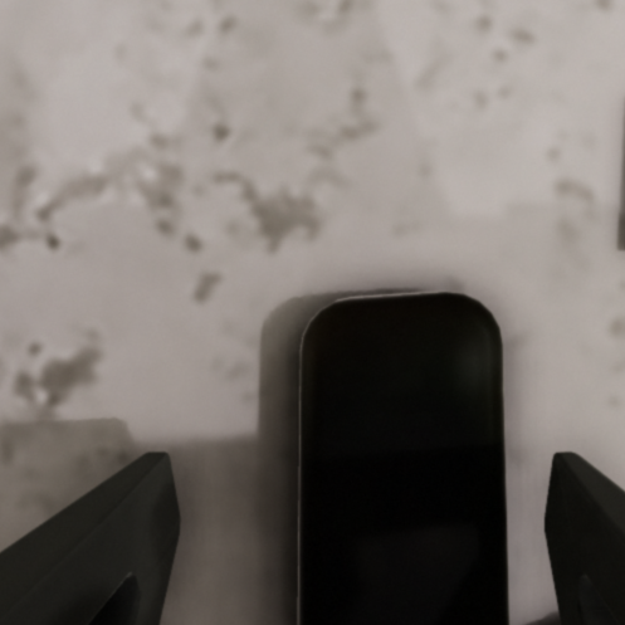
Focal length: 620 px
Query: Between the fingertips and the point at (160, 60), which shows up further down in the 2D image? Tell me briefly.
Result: The fingertips are further down in the 2D image.
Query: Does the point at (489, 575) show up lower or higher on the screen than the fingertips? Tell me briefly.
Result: In the 2D image, the point at (489, 575) appears lower than the fingertips.
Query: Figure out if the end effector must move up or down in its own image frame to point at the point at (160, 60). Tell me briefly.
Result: Up from the camera's view.
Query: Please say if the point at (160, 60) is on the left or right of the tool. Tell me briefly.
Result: Left, judging by the image.
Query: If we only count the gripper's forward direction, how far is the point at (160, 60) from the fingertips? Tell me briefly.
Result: About 0.040m, forward only.
